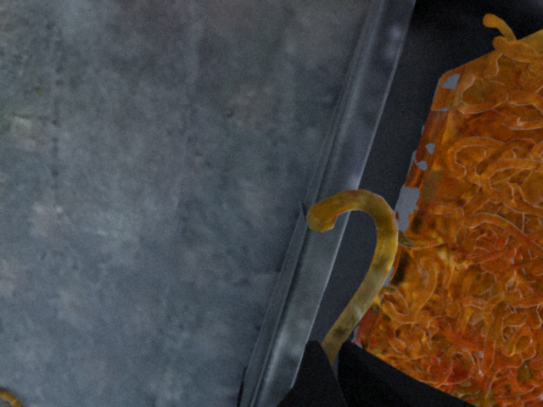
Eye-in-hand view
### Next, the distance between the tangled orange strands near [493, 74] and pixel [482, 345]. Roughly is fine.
About 13 centimetres.

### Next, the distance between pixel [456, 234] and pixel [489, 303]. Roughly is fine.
About 3 centimetres.

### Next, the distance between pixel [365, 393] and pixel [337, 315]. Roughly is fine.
About 17 centimetres.

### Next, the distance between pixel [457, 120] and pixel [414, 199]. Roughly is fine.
About 5 centimetres.

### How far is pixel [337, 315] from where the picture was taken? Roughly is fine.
About 24 centimetres.

